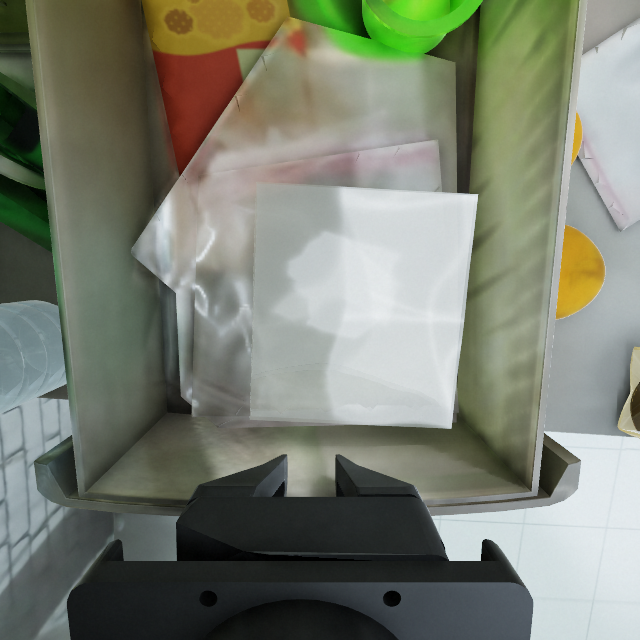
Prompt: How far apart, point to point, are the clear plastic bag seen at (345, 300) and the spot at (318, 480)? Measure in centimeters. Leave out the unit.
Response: 9.6

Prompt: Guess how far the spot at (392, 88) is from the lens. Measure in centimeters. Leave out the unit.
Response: 21.1

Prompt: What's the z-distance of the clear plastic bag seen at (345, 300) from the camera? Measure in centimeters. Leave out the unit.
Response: 19.7

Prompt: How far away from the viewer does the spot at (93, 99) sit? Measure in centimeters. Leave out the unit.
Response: 17.5

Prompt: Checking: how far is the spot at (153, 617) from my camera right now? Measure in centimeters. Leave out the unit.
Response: 8.0

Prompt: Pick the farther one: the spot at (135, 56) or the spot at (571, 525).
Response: spot at (571, 525)

